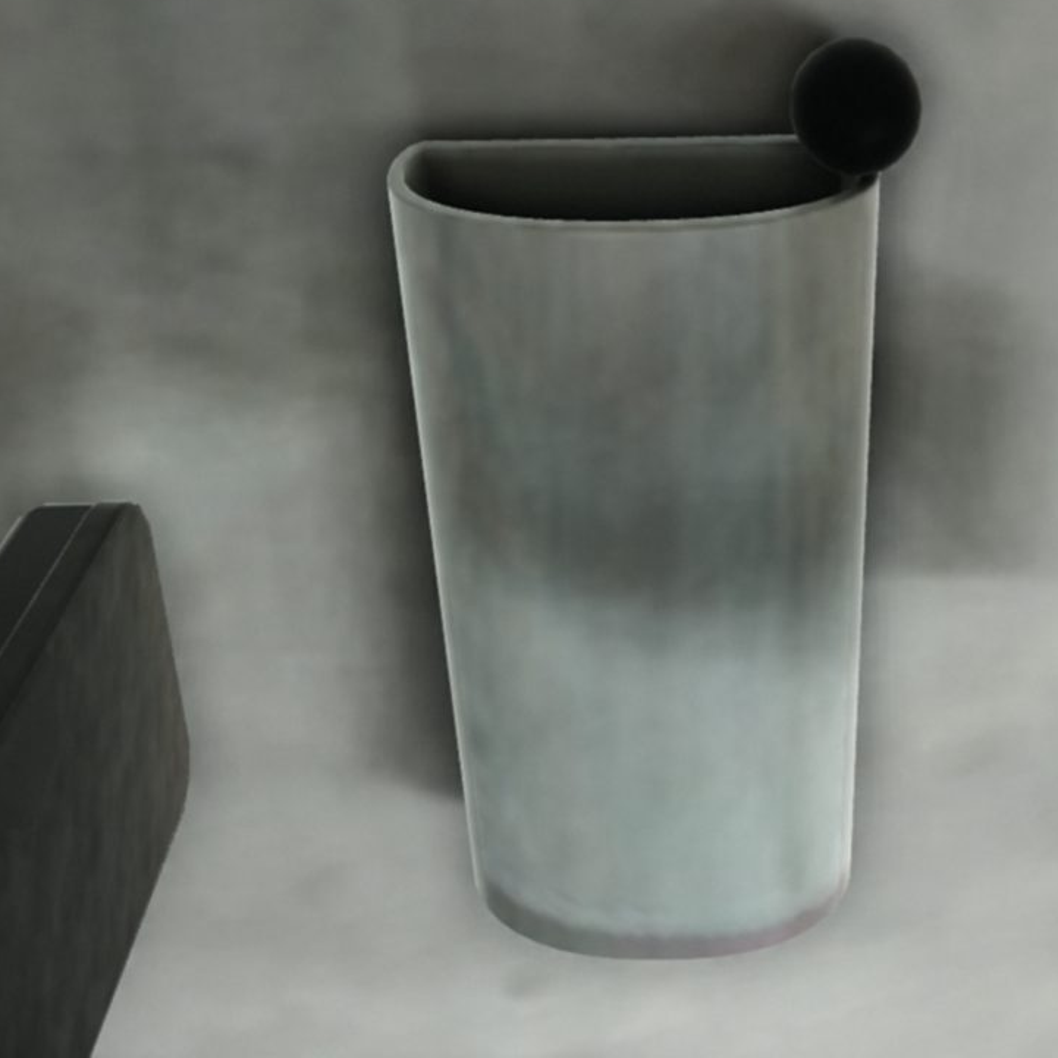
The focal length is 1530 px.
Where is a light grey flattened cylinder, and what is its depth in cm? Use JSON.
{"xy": [618, 526], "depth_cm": 8.6}
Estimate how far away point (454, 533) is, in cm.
9.1
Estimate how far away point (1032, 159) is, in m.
0.092
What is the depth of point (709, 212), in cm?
9.1
